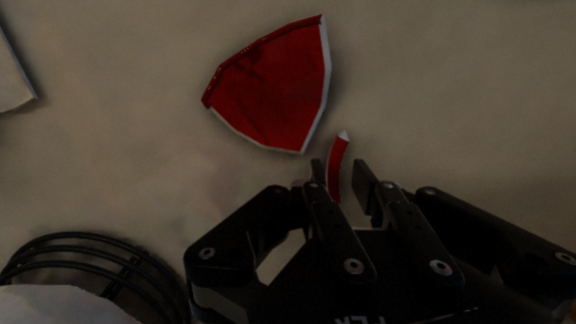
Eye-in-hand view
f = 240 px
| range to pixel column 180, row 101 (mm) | 167 |
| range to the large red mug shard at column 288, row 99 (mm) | 159 |
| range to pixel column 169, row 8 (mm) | 146 |
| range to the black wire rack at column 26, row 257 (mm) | 195 |
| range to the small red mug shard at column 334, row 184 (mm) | 172 |
